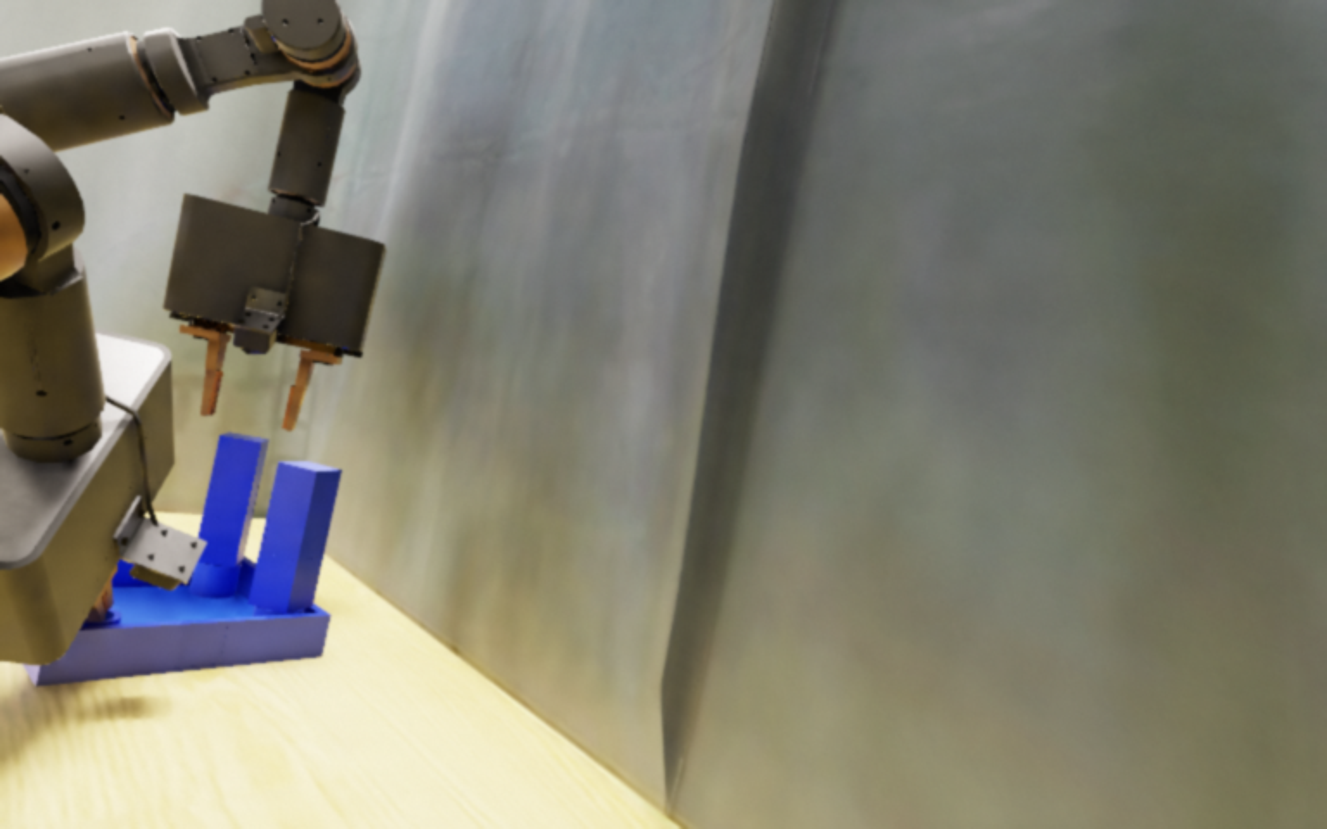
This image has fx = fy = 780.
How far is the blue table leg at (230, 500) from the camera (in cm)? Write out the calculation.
Physical span ~ 10.1 cm
Endpoints: (217, 564), (244, 435)
Span in the image = sqrt((244 - 217)**2 + (564 - 435)**2) = 132 px
Depth = focal length * physical span / span in the image = 780 * 10.1 / 132 = 59.7 cm
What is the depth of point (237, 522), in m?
0.602
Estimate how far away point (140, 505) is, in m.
0.416
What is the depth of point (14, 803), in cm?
32.5
